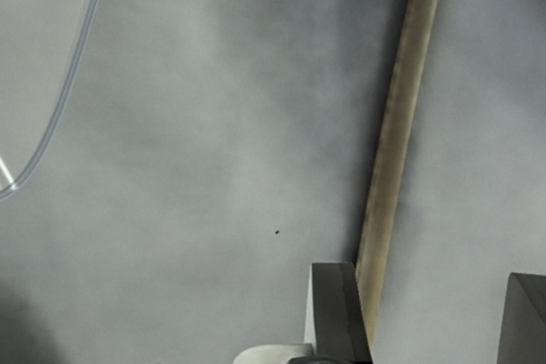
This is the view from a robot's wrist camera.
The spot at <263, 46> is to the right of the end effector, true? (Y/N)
N
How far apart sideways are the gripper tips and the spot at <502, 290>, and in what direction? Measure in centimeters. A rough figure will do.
right 2
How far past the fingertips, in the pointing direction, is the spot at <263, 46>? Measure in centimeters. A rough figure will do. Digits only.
2
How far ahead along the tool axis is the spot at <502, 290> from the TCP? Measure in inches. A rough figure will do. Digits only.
1
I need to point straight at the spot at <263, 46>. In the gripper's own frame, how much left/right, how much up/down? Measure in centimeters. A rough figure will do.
left 3, then up 4
